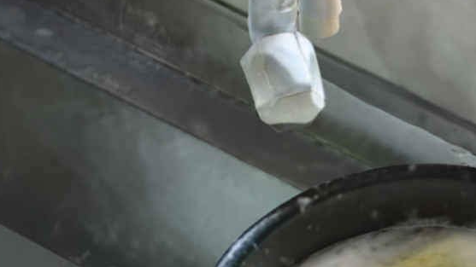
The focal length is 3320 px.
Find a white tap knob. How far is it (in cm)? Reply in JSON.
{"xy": [301, 94], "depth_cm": 187.2}
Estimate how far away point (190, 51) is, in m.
2.156
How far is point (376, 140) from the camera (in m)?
2.095
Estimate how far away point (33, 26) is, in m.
2.206
